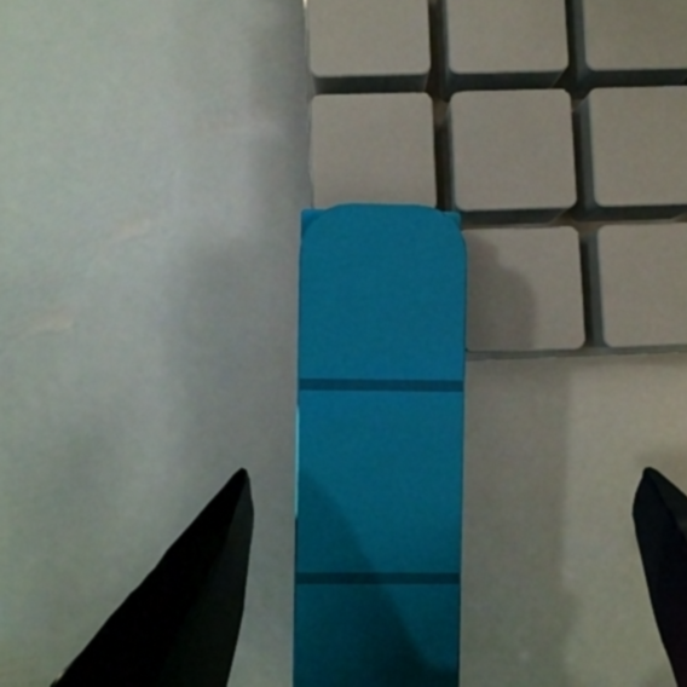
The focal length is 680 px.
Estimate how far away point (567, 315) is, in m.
0.153
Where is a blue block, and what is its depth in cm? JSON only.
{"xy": [358, 466], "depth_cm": 11.3}
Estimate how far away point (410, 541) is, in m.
0.113
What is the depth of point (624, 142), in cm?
15.7
